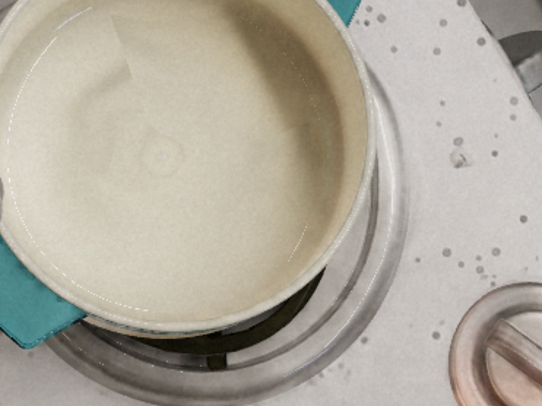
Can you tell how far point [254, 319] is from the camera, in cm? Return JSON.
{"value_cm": 98.0}

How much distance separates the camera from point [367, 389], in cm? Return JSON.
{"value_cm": 98.9}

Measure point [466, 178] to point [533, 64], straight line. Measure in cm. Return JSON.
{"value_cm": 6.4}

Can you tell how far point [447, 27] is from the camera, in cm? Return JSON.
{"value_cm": 100.8}

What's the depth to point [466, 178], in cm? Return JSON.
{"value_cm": 100.1}

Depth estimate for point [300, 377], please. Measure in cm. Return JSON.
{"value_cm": 97.8}

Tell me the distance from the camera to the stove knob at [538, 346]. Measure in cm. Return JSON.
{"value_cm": 97.7}

